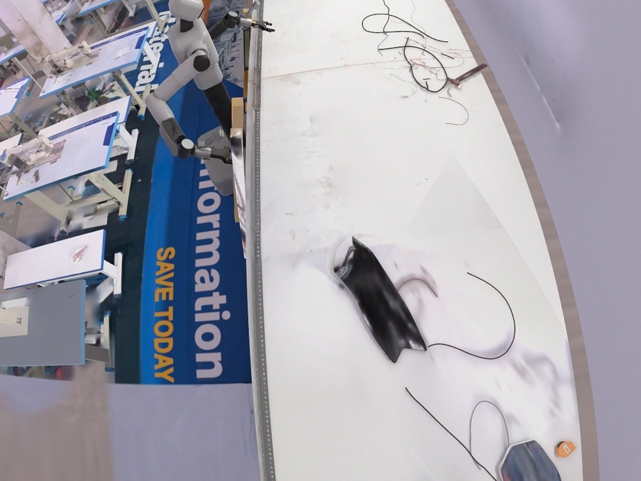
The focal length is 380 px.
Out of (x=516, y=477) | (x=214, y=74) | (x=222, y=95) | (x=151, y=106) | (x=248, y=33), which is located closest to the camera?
(x=516, y=477)

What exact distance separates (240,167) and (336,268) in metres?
0.57

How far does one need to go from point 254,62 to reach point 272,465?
2.10 m

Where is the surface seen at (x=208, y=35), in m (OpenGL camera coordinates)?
(-0.549, 0.997, -1.593)

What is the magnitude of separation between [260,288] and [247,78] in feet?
5.84

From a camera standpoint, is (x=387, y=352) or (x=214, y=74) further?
(x=214, y=74)

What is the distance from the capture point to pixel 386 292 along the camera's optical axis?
1466 mm

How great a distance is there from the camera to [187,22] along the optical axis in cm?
154.6

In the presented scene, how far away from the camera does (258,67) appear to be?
2.06 meters

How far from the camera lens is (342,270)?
1.52 m

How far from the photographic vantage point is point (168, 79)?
5.135 feet

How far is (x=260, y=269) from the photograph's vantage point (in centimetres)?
160.1

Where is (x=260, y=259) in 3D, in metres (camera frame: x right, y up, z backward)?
(-0.260, -0.082, -1.618)

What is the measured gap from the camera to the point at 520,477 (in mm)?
1125

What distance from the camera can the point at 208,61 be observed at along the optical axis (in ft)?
5.12

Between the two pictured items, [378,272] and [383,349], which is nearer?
[383,349]

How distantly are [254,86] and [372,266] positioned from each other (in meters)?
1.24
